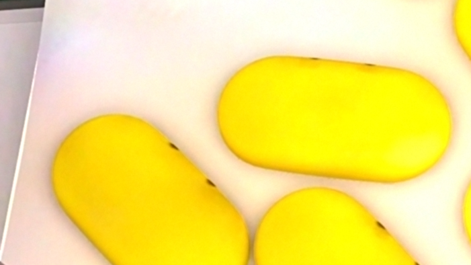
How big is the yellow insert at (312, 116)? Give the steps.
Real span ≈ 8.2 cm
Edges: (217, 105), (451, 132)
Apparent span = √((451 - 217)² + (132 - 105)²) = 236 px
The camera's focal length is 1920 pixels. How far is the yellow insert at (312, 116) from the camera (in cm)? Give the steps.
Distance = focal length · real span / apparent span = 1920 · 8.2 / 236 = 66.7 cm
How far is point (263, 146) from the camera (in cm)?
65.4
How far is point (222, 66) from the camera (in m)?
0.683
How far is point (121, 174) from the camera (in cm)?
64.9
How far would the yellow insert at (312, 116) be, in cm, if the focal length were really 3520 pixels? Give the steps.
Distance = focal length · real span / apparent span = 3520 · 8.2 / 236 = 122.3 cm
